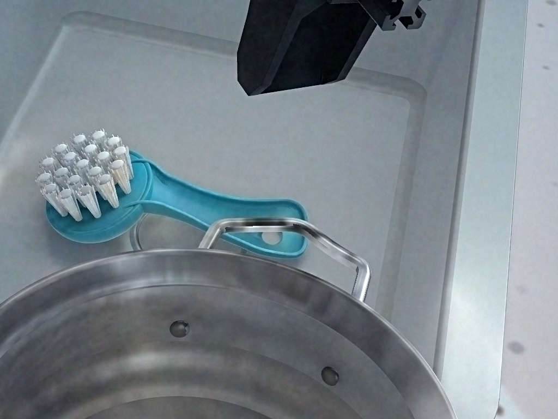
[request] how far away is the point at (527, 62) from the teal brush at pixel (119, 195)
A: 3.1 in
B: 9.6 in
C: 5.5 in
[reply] C
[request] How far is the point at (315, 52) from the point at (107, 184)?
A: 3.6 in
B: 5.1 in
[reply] B
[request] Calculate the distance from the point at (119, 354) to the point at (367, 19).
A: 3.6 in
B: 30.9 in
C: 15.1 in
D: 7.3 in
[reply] A
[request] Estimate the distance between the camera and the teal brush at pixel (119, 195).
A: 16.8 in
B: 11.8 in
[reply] A
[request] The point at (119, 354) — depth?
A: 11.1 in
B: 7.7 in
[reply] A
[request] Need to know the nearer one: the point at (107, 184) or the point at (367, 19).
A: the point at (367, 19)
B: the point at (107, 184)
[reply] A
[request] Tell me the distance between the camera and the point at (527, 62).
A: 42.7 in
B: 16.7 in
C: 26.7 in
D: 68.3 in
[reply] B
